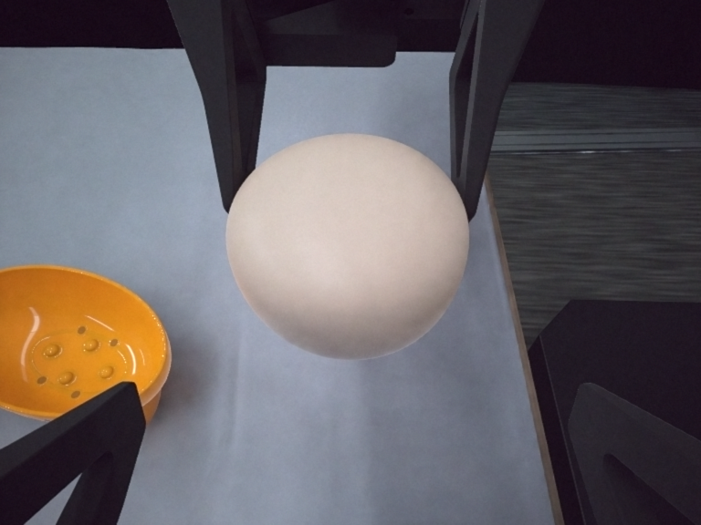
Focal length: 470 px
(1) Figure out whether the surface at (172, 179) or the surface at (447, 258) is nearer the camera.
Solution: The surface at (447, 258) is the nearer one.
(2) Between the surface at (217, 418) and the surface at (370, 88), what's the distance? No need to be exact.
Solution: I get 34 cm.
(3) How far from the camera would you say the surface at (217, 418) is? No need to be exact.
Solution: About 27 cm.
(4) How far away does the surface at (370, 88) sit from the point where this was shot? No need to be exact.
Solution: The surface at (370, 88) sits about 46 cm away.
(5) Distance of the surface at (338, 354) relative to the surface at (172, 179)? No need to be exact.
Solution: Straight line: 31 cm.
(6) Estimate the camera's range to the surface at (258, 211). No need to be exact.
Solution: 12 cm.
